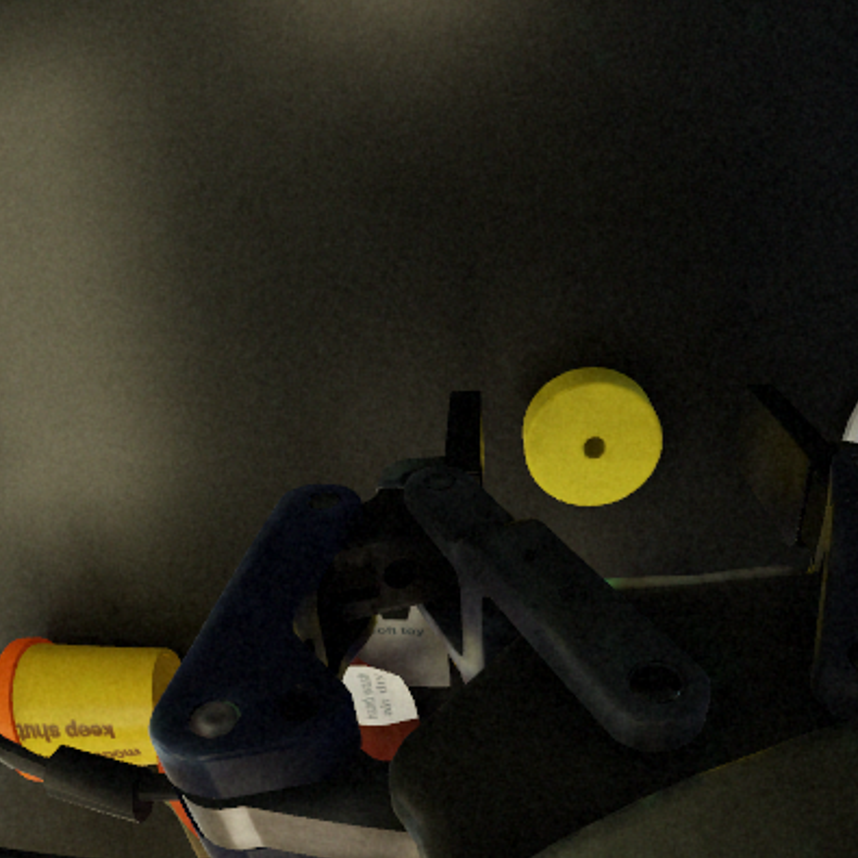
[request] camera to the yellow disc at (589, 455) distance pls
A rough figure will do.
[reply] Estimated at 18 cm.
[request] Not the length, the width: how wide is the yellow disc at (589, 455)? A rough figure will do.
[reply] Something like 3 cm.
